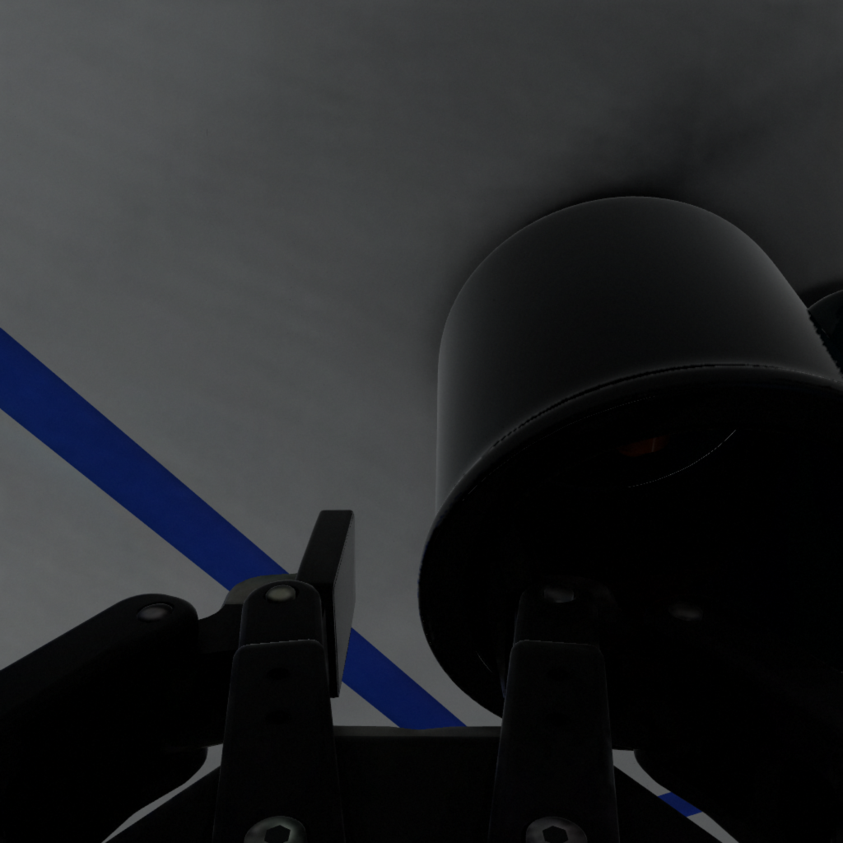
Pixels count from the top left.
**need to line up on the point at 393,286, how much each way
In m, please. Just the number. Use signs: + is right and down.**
-0.007, -0.051

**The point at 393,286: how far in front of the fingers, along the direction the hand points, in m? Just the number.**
0.062

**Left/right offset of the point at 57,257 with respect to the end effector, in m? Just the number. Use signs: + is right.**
-0.096

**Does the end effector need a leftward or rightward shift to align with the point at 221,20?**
left

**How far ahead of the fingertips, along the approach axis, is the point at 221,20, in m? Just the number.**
0.038

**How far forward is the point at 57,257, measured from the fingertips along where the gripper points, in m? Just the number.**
0.060

